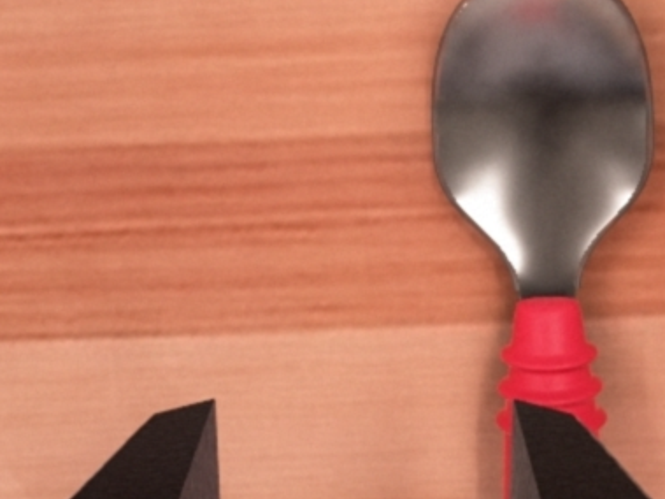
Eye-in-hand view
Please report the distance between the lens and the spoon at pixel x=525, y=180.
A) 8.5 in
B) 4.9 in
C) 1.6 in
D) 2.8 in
A

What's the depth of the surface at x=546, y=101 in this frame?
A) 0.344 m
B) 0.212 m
B

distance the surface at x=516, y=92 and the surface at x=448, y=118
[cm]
1.2 cm

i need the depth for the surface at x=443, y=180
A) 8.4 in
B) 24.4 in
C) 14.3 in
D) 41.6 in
A

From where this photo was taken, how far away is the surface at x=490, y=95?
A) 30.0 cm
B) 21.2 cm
B

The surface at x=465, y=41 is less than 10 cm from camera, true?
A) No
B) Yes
A

